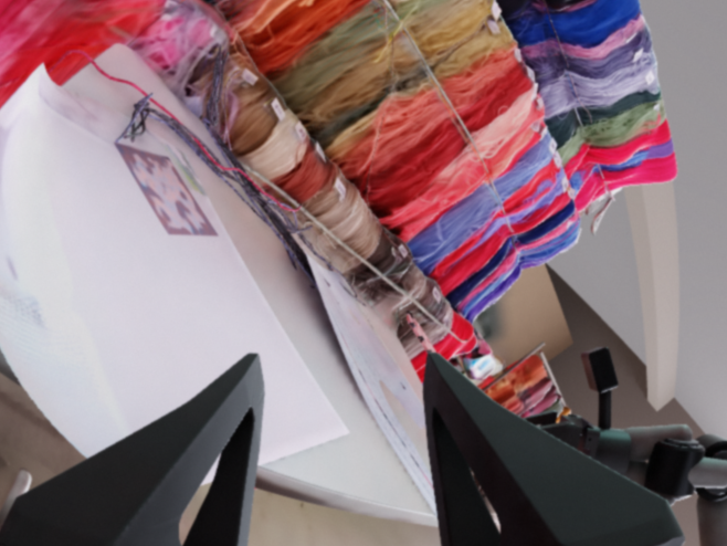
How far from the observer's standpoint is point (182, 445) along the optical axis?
0.202 feet

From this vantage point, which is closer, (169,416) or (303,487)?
(169,416)

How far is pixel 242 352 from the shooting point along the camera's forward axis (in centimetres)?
22.6

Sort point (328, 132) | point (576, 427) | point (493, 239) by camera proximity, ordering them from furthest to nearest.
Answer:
1. point (493, 239)
2. point (328, 132)
3. point (576, 427)

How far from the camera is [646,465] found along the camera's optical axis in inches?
13.50

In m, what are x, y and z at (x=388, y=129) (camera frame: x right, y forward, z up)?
(0.034, 0.566, 0.193)

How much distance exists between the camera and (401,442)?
370 millimetres

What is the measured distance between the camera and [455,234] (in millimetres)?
717

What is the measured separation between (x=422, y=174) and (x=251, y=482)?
568mm

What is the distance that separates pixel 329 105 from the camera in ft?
1.722

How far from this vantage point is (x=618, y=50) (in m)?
0.607

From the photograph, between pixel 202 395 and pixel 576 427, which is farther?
pixel 576 427

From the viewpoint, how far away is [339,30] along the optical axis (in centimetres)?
48.9

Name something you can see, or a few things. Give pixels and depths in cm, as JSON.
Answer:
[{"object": "white paper list", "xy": [360, 343], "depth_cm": 46.7}, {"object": "thread rack", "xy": [379, 273], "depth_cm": 61.6}]

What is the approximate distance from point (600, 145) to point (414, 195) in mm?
452

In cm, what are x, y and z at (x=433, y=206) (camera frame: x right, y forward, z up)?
(10.8, 66.0, 10.3)

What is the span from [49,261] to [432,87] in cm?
54.0

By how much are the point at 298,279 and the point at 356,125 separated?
23.9 centimetres
